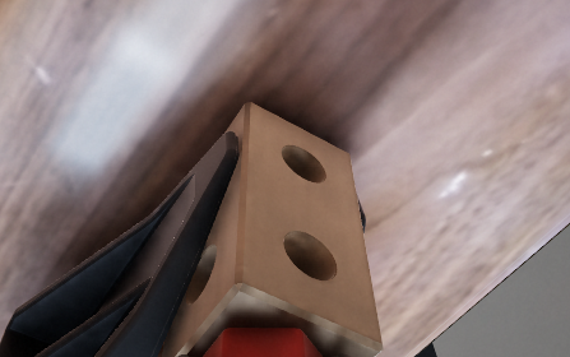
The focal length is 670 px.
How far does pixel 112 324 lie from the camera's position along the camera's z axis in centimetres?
14.0

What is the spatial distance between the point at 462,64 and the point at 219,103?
5.7cm

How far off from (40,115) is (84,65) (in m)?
0.018

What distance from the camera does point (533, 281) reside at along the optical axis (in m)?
1.376

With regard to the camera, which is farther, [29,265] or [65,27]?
[29,265]

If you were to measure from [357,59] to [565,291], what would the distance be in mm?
1381

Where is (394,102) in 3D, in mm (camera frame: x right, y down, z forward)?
(26, -18, 161)

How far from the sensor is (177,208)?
0.146 m

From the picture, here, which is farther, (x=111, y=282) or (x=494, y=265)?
(x=494, y=265)

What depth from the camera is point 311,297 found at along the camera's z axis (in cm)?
11.5

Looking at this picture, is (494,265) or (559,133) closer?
(559,133)

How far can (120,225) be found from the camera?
0.577ft

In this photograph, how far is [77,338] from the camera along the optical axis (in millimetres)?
140

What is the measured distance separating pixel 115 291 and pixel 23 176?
0.126ft

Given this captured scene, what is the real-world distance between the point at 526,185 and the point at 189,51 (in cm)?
9.2

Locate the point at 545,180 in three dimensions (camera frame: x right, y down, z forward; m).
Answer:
(0.066, 0.001, 0.176)

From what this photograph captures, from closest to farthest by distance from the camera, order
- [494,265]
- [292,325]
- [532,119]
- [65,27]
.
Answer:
[292,325] → [65,27] → [532,119] → [494,265]

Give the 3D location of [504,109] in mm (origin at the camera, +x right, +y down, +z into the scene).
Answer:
(52, -17, 164)

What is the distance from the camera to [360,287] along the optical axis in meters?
0.125

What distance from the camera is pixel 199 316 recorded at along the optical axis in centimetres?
11.6

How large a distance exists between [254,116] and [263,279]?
5.0 centimetres

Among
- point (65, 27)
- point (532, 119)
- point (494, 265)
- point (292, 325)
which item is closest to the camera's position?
point (292, 325)

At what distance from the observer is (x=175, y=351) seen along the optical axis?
119mm
